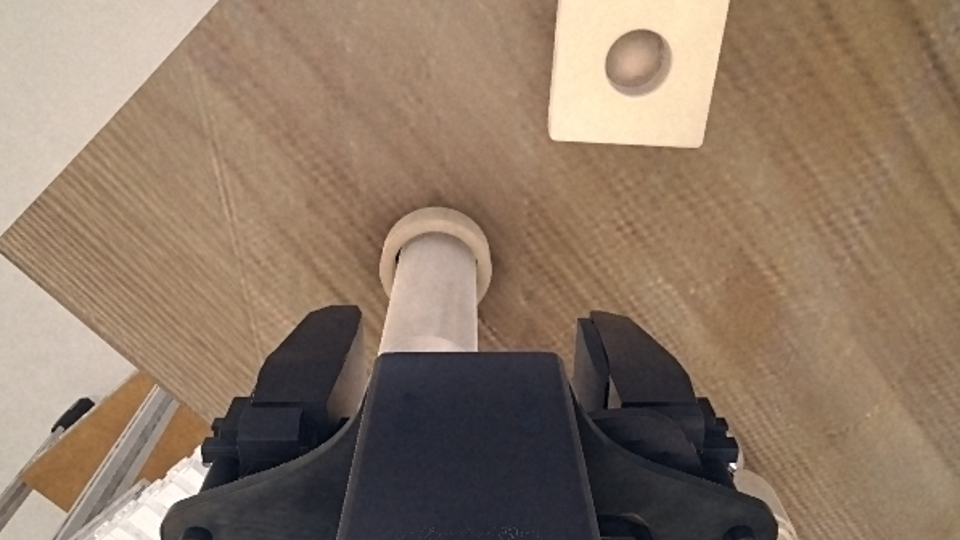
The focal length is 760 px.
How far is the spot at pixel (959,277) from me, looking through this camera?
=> 303 millimeters
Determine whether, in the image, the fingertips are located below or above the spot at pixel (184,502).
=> above
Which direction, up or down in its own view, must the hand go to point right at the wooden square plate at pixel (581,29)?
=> up
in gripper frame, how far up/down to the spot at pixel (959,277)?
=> down 37 millimeters
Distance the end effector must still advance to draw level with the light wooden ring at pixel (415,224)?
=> 94 millimeters
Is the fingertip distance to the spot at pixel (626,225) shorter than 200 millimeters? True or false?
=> true
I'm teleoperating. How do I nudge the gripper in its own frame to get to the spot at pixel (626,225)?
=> right 60 millimeters, down 14 millimeters and forward 111 millimeters
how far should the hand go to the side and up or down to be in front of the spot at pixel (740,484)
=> right 102 millimeters and down 100 millimeters
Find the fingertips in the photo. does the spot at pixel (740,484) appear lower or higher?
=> lower
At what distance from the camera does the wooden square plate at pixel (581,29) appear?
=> 198 millimeters
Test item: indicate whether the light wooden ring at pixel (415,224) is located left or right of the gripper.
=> left
